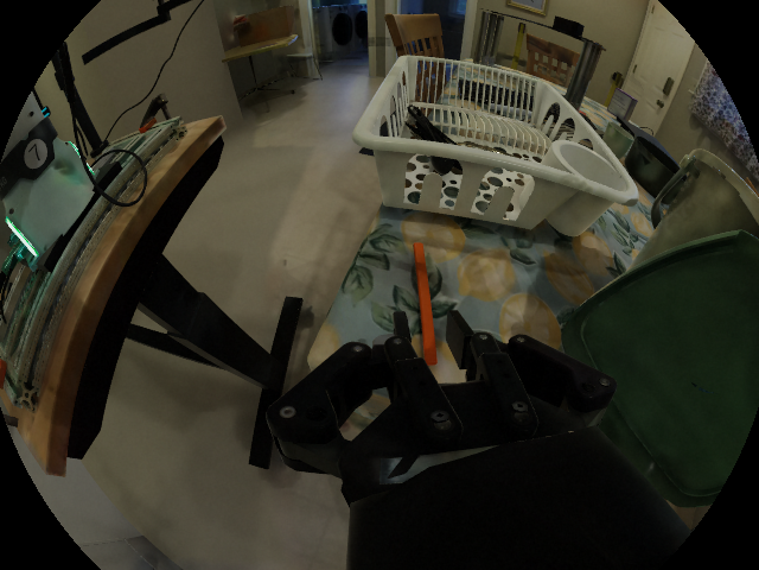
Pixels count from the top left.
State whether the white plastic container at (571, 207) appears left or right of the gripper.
right
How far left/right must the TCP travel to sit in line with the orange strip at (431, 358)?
right by 0.016 m
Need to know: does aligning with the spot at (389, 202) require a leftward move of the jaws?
yep
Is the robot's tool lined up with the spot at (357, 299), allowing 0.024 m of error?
nope
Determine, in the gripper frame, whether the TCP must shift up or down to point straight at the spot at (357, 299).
down
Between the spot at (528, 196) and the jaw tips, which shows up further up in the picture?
the spot at (528, 196)
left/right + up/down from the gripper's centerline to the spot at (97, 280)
left by 0.360 m / up by 0.020 m
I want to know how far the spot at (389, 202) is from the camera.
0.318 m
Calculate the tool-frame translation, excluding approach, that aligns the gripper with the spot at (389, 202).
left by 0.016 m / up by 0.076 m
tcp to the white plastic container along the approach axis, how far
0.120 m
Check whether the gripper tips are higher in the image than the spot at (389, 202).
nope
